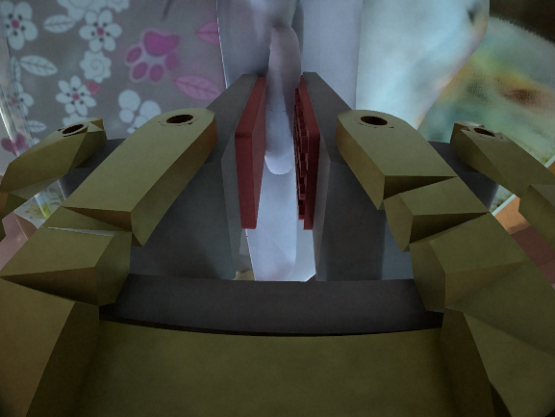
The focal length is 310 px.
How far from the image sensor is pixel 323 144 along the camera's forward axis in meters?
0.047

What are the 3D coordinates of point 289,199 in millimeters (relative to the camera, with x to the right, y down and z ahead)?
(5, -3, 120)

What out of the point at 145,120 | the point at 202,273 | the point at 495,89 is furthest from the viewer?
the point at 145,120

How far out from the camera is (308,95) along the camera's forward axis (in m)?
0.073

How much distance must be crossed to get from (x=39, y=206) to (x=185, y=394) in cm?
21.2

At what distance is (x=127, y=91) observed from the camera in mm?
142

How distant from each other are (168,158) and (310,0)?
0.099m

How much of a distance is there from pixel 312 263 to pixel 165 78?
13.6 cm

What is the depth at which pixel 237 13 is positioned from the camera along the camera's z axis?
3.25 inches

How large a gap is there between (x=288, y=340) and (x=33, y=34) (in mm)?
151

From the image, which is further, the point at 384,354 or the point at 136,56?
the point at 136,56

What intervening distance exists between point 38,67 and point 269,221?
0.131 m

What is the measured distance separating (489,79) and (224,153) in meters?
0.163

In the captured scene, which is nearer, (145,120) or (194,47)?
(194,47)

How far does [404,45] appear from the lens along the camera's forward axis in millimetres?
138

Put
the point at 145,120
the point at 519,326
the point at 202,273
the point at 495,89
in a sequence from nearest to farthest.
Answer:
the point at 519,326, the point at 202,273, the point at 495,89, the point at 145,120

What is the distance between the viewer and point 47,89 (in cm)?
11.3

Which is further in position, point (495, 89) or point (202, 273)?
point (495, 89)

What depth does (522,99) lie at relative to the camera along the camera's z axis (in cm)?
10.5

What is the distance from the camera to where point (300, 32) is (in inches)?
3.98

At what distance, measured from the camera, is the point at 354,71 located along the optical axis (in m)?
0.131

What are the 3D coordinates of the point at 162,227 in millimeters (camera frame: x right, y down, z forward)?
(-18, 3, 46)

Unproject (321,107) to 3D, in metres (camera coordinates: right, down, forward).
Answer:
(0.009, -0.021, 0.061)
